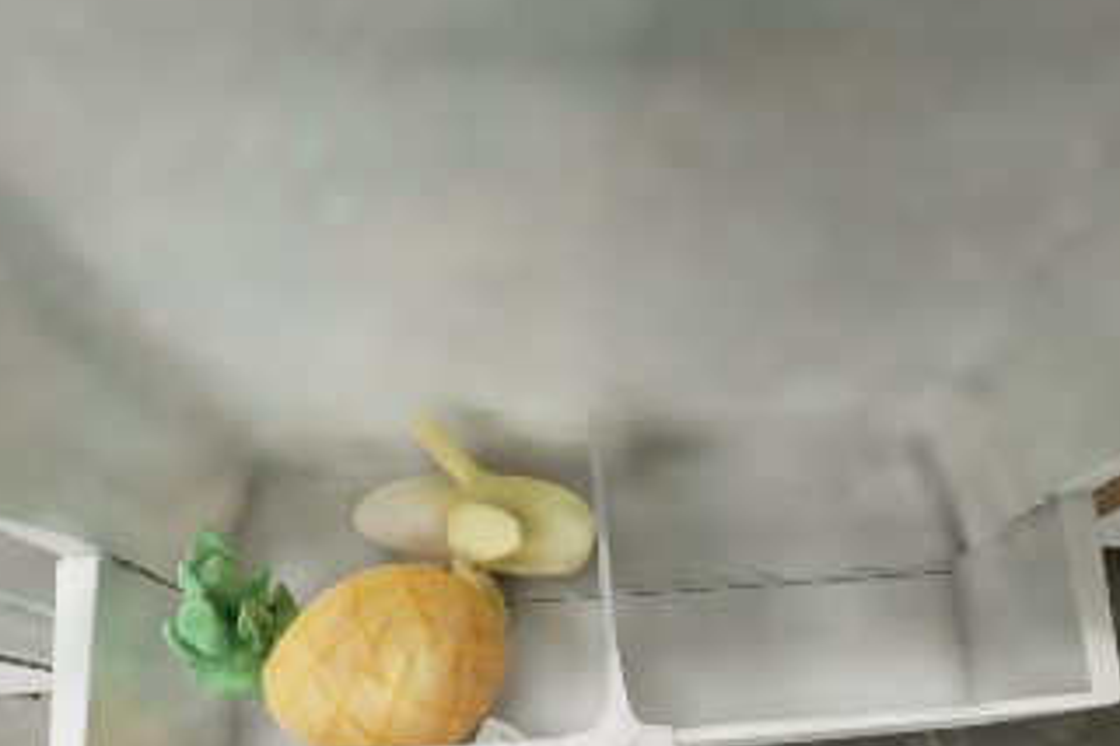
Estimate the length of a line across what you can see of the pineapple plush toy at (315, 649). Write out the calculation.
Real size ≈ 14.2 cm
Opposite edges: (165, 622), (500, 682)
Apparent size = √((500 − 165)² + (682 − 622)²) = 340 px
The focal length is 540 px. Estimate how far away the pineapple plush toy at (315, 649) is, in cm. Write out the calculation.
Distance from the camera = focal length × real size ÷ apparent size = 540 × 14.2 ÷ 340 = 22.6 cm
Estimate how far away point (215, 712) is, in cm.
26.3
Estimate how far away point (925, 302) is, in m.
0.26
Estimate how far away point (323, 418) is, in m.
0.30
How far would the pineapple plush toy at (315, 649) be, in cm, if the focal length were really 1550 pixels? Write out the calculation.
Distance from the camera = focal length × real size ÷ apparent size = 1550 × 14.2 ÷ 340 = 64.7 cm
